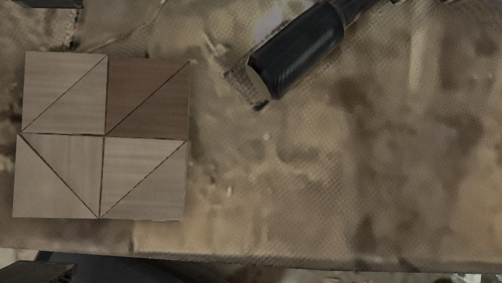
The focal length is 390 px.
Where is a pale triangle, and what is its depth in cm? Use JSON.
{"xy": [83, 150], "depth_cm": 23.8}
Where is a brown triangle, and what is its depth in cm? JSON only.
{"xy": [154, 115], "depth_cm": 24.2}
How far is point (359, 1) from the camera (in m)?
0.23
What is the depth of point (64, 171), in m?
0.24
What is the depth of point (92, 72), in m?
0.24
